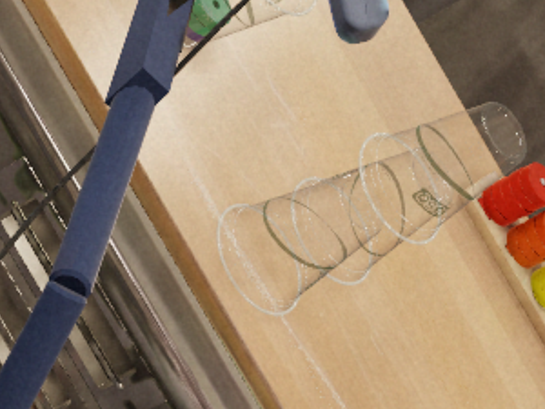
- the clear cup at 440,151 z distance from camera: 3.21 m
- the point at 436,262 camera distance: 3.48 m
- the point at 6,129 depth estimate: 3.26 m
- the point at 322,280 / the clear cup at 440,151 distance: 0.19 m
